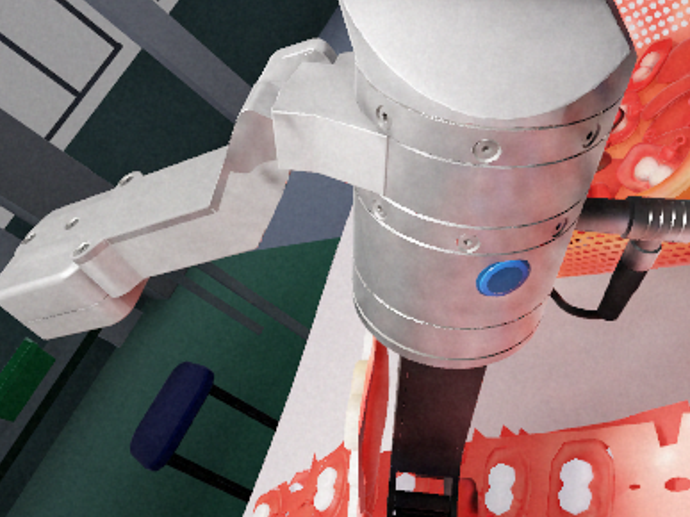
> Is the point at (514, 9) or is the point at (270, 138) the farther one from the camera?
1. the point at (514, 9)
2. the point at (270, 138)
2.
> the depth at the point at (405, 245)?
1. 19 centimeters
2. 14 centimeters
2.
> how far behind the point at (671, 38), depth-wise, is the point at (327, 394)?
1. 11 centimeters
2. 6 centimeters
3. 3 centimeters
4. 2 centimeters
1.
> As seen in the photo, which lies farther from the camera: the point at (489, 195) or the point at (309, 453)?
1. the point at (309, 453)
2. the point at (489, 195)
1.
